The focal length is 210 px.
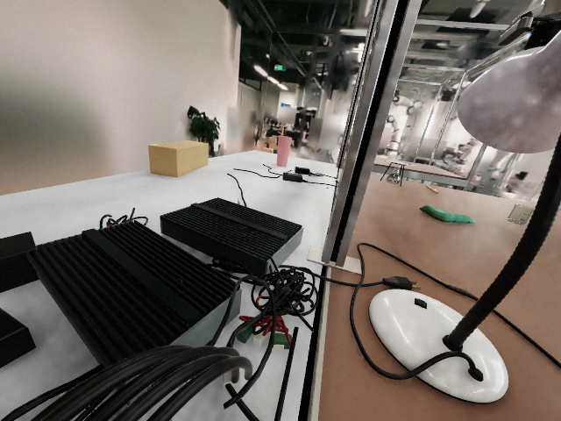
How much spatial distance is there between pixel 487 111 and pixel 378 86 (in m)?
0.125

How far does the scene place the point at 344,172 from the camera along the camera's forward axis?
326 mm

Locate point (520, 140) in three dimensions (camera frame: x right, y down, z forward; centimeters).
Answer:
(26.0, -7.6, 23.2)

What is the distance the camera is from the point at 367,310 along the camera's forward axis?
0.298 meters

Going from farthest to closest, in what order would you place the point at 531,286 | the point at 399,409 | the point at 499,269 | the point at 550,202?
1. the point at 499,269
2. the point at 531,286
3. the point at 399,409
4. the point at 550,202

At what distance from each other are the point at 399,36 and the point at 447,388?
0.388 m

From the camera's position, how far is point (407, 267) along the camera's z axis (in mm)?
415

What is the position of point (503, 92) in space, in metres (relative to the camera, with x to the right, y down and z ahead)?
(0.234, -0.124, 0.225)

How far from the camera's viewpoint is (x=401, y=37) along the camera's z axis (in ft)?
0.848

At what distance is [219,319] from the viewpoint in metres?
0.227

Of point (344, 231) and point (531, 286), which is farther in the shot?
point (531, 286)

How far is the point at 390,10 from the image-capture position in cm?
25.3

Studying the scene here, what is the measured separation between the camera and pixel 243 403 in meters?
0.175

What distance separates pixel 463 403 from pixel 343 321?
12.5 centimetres

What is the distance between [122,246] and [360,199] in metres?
0.346

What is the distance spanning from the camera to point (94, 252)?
10.60 inches

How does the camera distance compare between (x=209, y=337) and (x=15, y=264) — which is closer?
(x=209, y=337)
